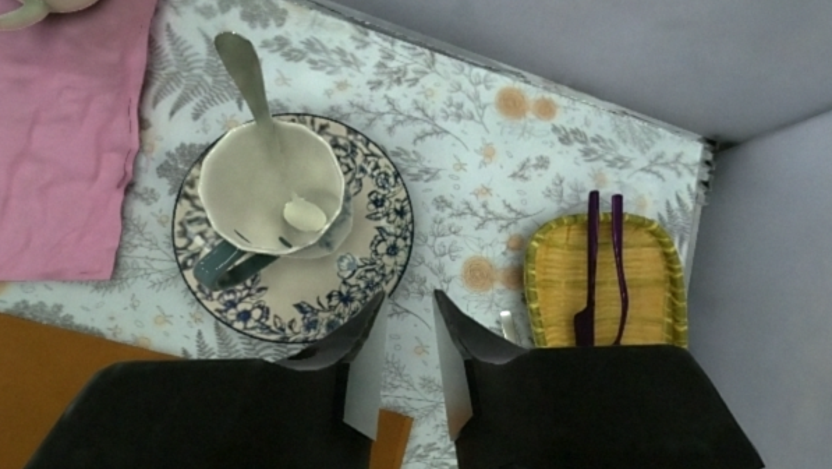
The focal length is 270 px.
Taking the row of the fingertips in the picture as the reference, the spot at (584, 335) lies below it.
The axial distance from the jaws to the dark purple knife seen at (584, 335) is 3.4 centimetres.
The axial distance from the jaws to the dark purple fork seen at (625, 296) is 5.9 centimetres.
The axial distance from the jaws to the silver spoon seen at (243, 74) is 8.2 centimetres.
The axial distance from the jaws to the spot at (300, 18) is 31.0 centimetres.
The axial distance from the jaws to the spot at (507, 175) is 18.7 centimetres.
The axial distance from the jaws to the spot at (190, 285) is 6.0 centimetres.
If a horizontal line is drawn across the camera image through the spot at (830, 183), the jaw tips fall below it.
